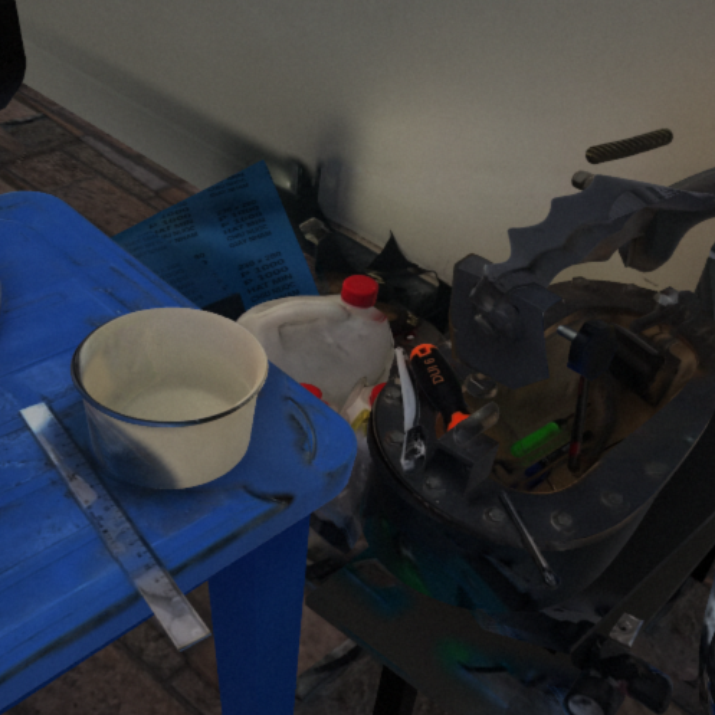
In this image, the depth of the ruler at (x=160, y=581) is roughly 23 in.
In this image, the depth of the thin dark rod at (x=583, y=384) is roughly 42 in.
In this image, the depth of pixel (x=537, y=472) is roughly 40 in.
In this image, the depth of pixel (x=215, y=471) is roughly 25 in.
In this image, the depth of pixel (x=320, y=318) is roughly 50 in.
